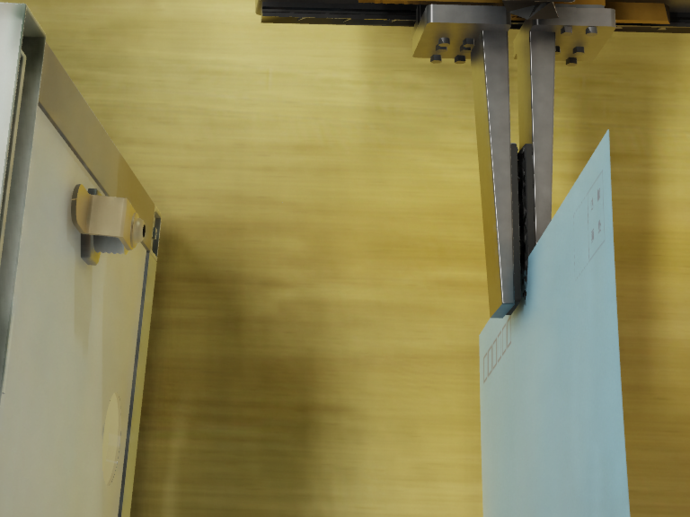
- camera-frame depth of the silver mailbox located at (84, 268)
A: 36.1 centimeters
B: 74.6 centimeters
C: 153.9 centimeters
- B
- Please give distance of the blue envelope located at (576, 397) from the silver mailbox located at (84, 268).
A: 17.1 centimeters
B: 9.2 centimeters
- A
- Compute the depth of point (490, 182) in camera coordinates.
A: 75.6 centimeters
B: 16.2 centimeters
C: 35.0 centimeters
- A
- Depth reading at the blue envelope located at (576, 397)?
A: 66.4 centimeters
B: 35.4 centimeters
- A
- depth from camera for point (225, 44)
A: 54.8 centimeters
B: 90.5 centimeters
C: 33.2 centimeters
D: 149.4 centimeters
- B
